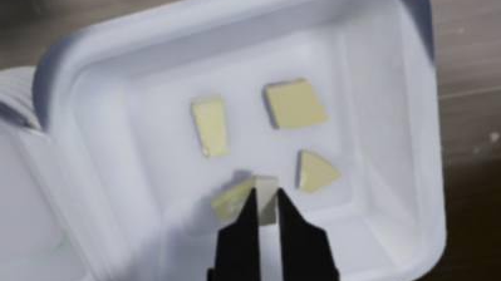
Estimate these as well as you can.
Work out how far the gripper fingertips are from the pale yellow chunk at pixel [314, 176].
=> about 52 mm
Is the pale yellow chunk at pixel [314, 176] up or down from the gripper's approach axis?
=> down
